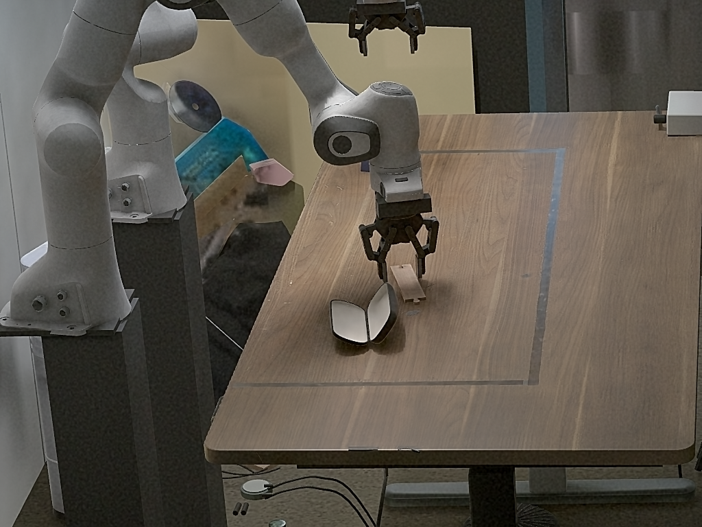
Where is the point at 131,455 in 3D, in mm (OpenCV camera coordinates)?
(-377, 328, 4254)

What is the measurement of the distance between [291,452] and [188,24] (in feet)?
3.702

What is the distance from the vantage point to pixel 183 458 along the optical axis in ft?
15.803

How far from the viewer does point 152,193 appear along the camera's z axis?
4611 millimetres

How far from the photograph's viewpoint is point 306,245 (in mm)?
4451

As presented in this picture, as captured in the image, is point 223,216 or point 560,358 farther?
point 223,216

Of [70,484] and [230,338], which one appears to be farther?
[230,338]

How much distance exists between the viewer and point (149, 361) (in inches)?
186.77

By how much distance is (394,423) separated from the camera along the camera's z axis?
12.363ft

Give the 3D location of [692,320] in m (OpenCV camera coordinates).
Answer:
(0.554, 0.093, 4.033)

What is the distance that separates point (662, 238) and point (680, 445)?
79.5cm

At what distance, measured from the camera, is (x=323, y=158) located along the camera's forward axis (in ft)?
13.566

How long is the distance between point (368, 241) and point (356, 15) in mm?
687

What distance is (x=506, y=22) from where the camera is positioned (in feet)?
20.073

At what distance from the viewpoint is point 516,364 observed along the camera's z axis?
12.893 feet

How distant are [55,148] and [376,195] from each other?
22.07 inches

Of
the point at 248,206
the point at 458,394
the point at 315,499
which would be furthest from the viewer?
the point at 248,206
